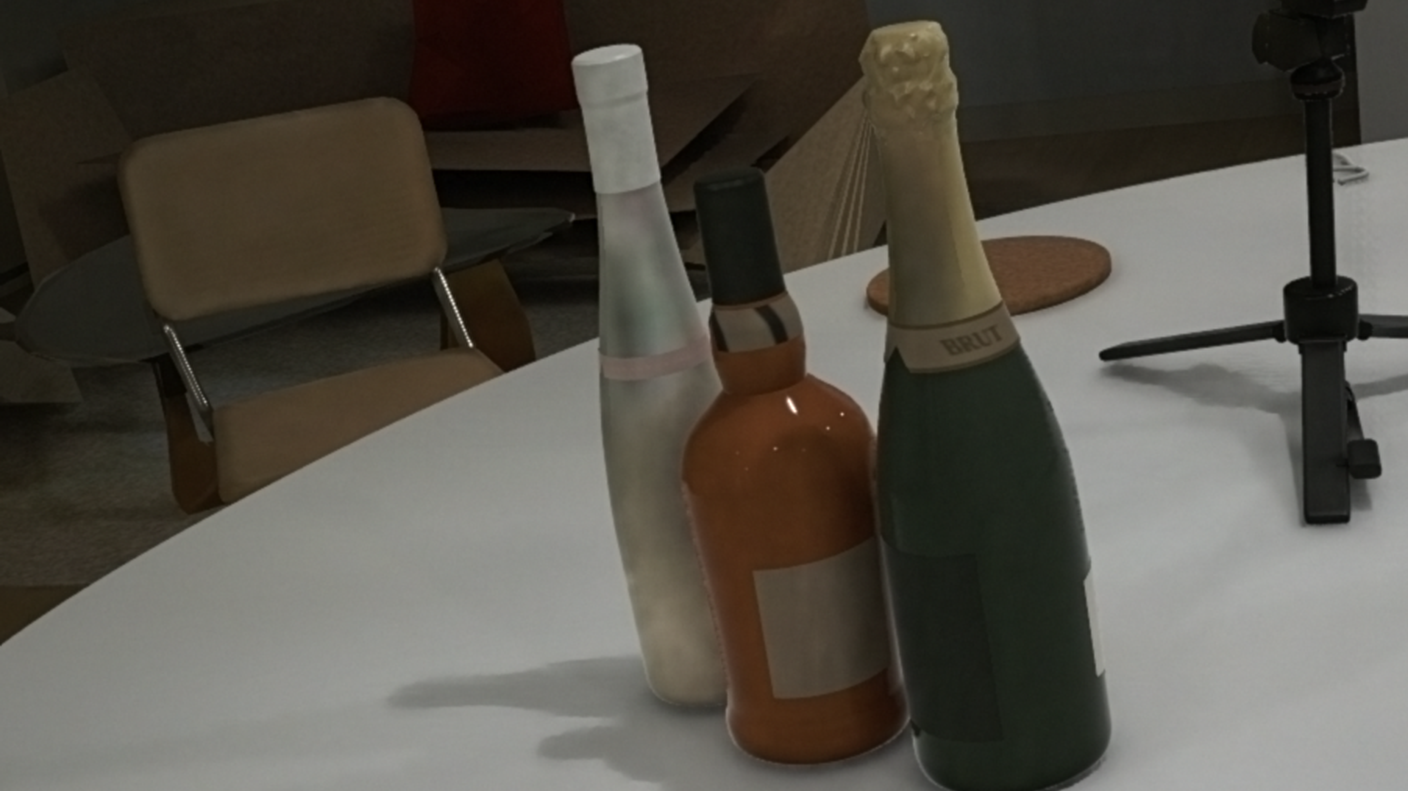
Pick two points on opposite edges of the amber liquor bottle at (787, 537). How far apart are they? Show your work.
Real size ≈ 26.1 cm
Edge pixels: (744, 167), (814, 764)
Apparent size = sqrt((814 - 744)^2 + (764 - 167)^2) = 601 px
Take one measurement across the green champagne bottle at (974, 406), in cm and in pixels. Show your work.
Real size ≈ 6.9 cm
Edge pixels: (877, 422), (1047, 395)
Apparent size = sqrt((1047 - 877)^2 + (422 - 395)^2) = 172 px
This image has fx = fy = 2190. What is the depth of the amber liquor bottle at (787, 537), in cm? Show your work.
Distance = focal length * real size / apparent size = 2190 * 26.1 / 601 = 95.1 cm
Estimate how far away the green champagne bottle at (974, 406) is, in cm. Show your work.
Distance = focal length * real size / apparent size = 2190 * 6.9 / 172 = 87.9 cm
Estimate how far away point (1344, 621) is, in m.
1.022
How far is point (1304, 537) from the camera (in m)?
1.117
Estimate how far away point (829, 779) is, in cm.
95.7
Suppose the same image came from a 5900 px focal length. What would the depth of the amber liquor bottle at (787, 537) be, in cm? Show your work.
Distance = focal length * real size / apparent size = 5900 * 26.1 / 601 = 256.2 cm
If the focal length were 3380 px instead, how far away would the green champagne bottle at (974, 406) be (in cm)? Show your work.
Distance = focal length * real size / apparent size = 3380 * 6.9 / 172 = 135.6 cm
